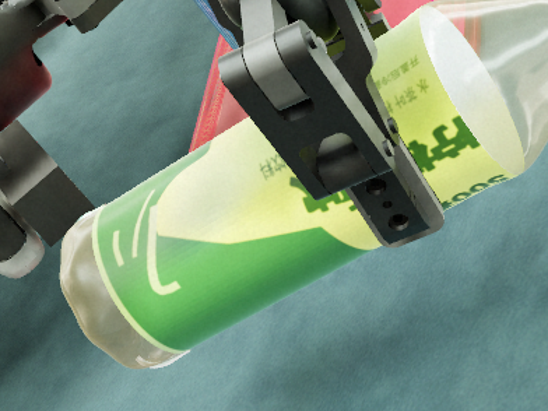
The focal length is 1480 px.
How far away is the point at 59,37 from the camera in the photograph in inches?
37.55

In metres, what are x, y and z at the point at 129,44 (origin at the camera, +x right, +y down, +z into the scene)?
(-0.086, -0.096, 0.880)

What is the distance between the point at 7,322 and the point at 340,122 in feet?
1.187

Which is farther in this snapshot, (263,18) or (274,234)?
(274,234)

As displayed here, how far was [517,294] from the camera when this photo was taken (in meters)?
0.521

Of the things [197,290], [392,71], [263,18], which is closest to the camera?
[263,18]

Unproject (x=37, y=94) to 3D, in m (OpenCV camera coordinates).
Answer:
(-0.100, -0.047, 0.626)

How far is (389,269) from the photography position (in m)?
0.575

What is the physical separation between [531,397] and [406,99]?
0.356 ft

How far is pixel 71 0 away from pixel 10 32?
39mm

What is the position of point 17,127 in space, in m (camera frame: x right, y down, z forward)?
(-0.118, -0.036, 0.683)

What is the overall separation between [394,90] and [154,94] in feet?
1.226

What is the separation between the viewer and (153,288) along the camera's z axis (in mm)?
490

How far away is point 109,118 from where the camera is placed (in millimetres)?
821

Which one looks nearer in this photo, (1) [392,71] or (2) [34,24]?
(1) [392,71]

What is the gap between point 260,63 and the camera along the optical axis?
1.257 ft

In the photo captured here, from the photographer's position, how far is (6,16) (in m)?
0.597

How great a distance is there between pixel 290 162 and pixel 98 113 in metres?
0.439

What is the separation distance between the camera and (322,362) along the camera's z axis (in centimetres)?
55.7

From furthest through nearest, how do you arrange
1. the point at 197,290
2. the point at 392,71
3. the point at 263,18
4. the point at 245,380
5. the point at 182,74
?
the point at 182,74 > the point at 245,380 > the point at 197,290 > the point at 392,71 > the point at 263,18

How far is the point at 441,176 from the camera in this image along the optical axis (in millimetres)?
456

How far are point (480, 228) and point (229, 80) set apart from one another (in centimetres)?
20.0
